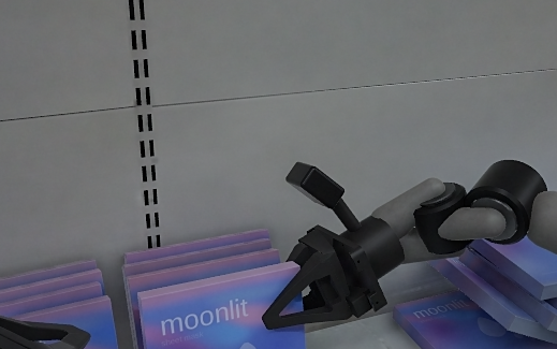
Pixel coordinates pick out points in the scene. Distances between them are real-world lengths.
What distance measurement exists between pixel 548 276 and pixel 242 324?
13.38 inches

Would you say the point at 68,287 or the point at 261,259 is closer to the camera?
the point at 68,287

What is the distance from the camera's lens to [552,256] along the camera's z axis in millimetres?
694

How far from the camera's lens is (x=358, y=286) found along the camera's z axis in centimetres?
59.0

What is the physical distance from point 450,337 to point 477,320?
5.3 cm

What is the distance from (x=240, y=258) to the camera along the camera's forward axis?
596 mm

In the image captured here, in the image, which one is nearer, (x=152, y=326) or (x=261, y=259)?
(x=152, y=326)

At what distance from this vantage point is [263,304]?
22.07 inches

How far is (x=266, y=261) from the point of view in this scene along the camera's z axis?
1.982 feet

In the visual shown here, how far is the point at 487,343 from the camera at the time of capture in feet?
2.246

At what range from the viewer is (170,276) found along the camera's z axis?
22.52 inches

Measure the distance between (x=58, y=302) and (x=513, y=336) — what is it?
48.9 cm

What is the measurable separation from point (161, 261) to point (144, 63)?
0.596 ft

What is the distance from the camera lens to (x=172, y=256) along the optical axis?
60.7cm

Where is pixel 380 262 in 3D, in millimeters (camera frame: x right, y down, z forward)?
(97, 83, 576)

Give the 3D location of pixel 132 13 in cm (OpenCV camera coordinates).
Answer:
(-12.1, -13.4, 53.1)
